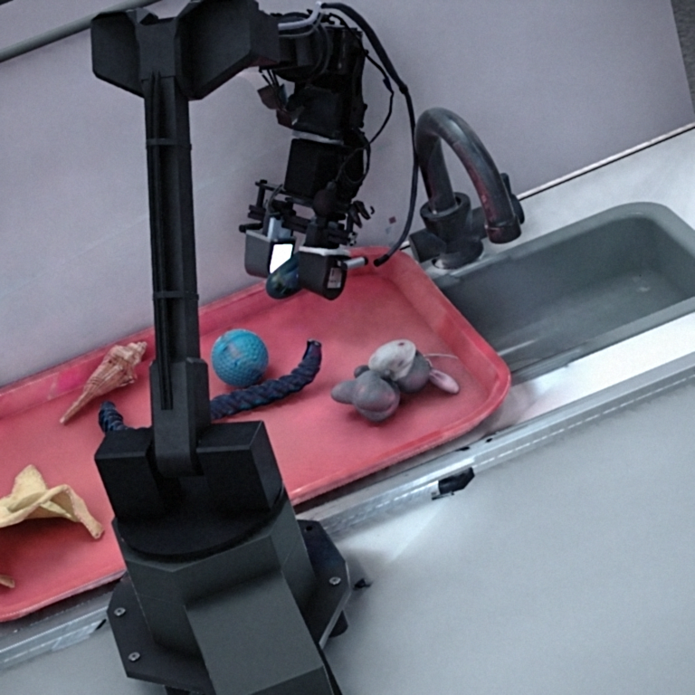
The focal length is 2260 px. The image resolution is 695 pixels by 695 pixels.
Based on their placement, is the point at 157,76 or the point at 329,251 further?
the point at 329,251

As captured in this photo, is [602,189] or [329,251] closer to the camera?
[329,251]

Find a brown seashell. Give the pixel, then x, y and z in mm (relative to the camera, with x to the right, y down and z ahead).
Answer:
[109,376], at (-174, 22, 1657)

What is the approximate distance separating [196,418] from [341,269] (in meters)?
0.330

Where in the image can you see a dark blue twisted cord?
[255,400]

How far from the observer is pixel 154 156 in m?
1.324

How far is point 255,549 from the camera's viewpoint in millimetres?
1310

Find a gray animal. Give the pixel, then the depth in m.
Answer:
(376, 384), 1.518 m

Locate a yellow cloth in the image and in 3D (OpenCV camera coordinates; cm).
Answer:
[23, 502], at (-21.8, 10.4, 152.0)

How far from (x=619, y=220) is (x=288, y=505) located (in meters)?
0.487

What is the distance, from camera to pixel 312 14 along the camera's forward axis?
1.525m

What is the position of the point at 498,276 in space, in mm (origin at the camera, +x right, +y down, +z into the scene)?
(113, -53, 1702)

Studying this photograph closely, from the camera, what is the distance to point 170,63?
1.334m

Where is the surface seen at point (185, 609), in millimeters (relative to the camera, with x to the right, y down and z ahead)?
(-94, 152, 1310)

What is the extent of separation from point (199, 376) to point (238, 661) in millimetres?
174

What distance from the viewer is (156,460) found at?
131.9cm

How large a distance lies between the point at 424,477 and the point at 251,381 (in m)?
0.206

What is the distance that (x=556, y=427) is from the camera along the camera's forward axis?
58.35 inches

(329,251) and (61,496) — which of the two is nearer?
(61,496)

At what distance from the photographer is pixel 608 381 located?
1524mm

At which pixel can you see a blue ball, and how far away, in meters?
[247, 354], 1.614 meters

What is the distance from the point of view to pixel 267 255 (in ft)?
5.429
